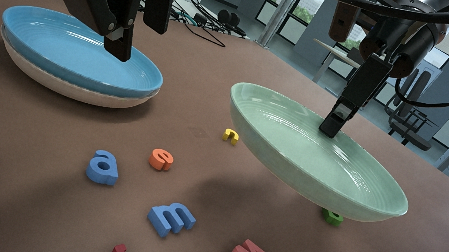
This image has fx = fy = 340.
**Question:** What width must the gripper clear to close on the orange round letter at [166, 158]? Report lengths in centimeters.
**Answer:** 2.4

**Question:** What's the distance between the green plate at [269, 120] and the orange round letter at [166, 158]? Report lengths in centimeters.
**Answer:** 12.5

